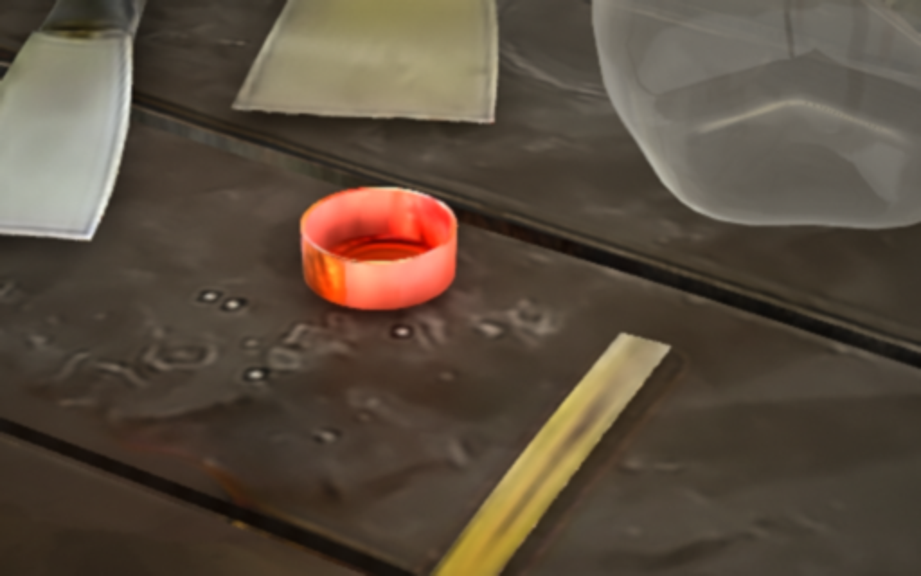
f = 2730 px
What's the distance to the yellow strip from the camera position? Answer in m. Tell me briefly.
In camera coordinates, the yellow strip has a depth of 0.489 metres.
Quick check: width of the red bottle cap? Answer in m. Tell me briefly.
Edge to edge, the red bottle cap spans 0.030 metres.
